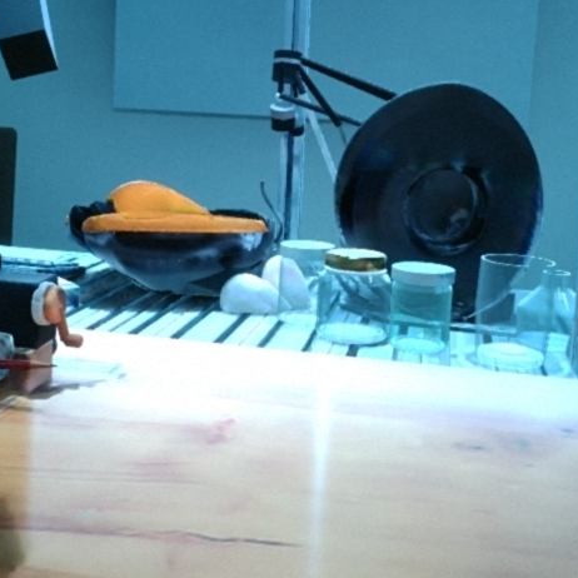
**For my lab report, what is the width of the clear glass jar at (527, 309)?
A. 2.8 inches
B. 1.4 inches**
A

